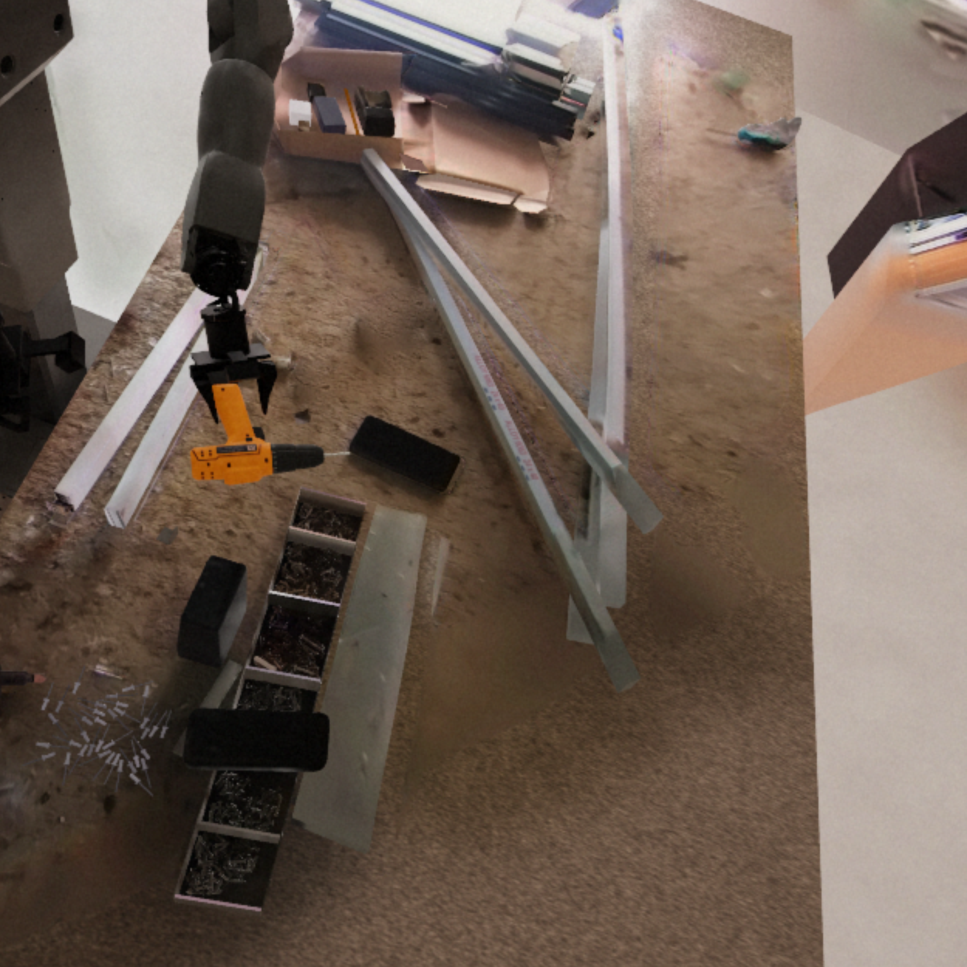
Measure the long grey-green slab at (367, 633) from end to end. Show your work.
Real span ~ 46.6 cm
Edge pixels: (329, 839), (391, 507)
Span in the image = sqrt((391 - 329)**2 + (839 - 507)**2) = 338 px
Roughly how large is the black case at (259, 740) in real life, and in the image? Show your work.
Real span ~ 16.7 cm
Edge pixels: (185, 738), (327, 743)
Span in the image = sqrt((327 - 185)**2 + (743 - 738)**2) = 142 px
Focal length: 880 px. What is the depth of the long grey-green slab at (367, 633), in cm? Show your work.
Depth = focal length * real span / span in the image = 880 * 46.6 / 338 = 121.3 cm
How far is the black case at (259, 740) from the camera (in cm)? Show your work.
Depth = focal length * real span / span in the image = 880 * 16.7 / 142 = 103.5 cm
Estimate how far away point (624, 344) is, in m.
1.621
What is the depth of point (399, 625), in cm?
122.7
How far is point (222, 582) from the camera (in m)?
1.092
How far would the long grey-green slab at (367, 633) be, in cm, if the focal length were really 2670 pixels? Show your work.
Depth = focal length * real span / span in the image = 2670 * 46.6 / 338 = 368.1 cm
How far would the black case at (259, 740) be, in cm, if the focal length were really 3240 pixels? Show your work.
Depth = focal length * real span / span in the image = 3240 * 16.7 / 142 = 381.0 cm
